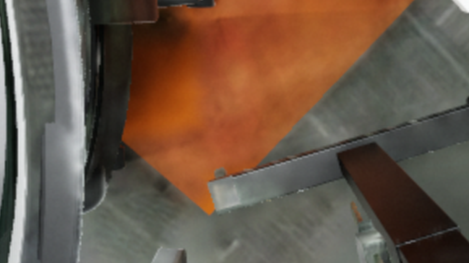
pixel (70, 228) sideways correction = left by 13.7 cm
depth at pixel (72, 38) = 33.7 cm
gripper-frame vertical shift to pixel (72, 38) = up by 3.5 cm
end effector to pixel (70, 228) axial = 14.4 cm
TCP lateral offset to pixel (72, 38) = left by 12.9 cm
